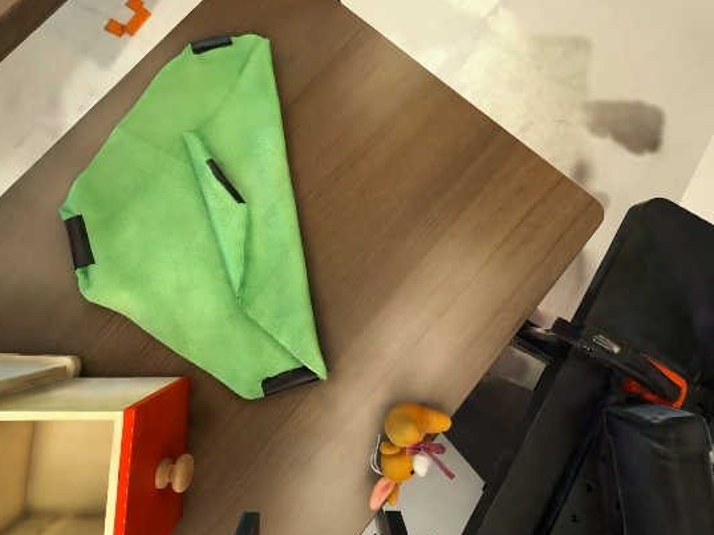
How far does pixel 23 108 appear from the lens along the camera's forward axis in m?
0.98

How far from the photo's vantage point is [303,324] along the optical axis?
0.28 meters

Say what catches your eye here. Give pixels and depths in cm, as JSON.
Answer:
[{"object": "green cloth", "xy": [147, 236], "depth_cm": 28.3}, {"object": "orange plush toy", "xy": [412, 449], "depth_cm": 25.3}]

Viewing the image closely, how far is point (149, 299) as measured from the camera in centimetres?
27.7

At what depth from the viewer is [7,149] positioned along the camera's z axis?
95.9cm

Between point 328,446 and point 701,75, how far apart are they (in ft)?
5.48

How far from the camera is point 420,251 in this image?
307 millimetres

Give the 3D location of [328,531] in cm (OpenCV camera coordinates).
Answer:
(-2.8, 22.1, 27.3)

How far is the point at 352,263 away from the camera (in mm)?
300

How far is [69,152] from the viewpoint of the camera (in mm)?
286

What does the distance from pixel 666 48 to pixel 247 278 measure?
5.341 feet

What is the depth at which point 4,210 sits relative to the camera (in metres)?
0.28

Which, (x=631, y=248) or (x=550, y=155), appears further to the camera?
(x=550, y=155)

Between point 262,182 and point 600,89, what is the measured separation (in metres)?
1.33

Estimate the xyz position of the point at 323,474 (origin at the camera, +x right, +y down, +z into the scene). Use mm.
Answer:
(-33, 176, 277)

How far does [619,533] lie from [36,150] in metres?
1.56

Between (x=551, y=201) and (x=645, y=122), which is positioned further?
(x=645, y=122)

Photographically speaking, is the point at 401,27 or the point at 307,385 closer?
the point at 307,385
